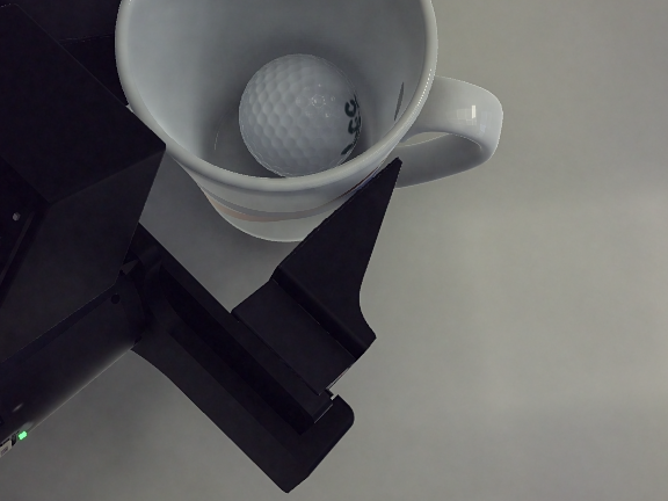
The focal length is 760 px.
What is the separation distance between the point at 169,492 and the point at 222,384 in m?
0.12

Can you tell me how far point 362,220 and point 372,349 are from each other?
0.320 feet

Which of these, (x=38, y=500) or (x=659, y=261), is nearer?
(x=38, y=500)

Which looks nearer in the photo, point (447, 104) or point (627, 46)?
point (447, 104)

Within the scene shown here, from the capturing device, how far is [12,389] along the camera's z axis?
161 mm

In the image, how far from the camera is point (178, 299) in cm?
18.8

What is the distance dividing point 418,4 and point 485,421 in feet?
0.54

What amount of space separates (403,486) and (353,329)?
0.13 meters

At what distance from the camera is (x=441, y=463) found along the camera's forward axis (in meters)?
0.29

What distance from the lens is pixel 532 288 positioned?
307mm

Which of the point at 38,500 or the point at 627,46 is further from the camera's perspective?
the point at 627,46

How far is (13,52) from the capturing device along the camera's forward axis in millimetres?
134

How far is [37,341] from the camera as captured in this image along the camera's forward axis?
6.44 inches

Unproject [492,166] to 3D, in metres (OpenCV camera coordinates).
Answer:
(0.066, -0.035, 0.318)

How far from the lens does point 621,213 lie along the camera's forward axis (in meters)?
0.32

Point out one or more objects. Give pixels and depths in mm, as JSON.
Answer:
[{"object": "white golf ball", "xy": [304, 135], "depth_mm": 250}]

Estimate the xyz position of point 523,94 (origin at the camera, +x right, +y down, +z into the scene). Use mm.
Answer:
(81, -66, 326)

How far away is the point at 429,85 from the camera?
7.74 inches
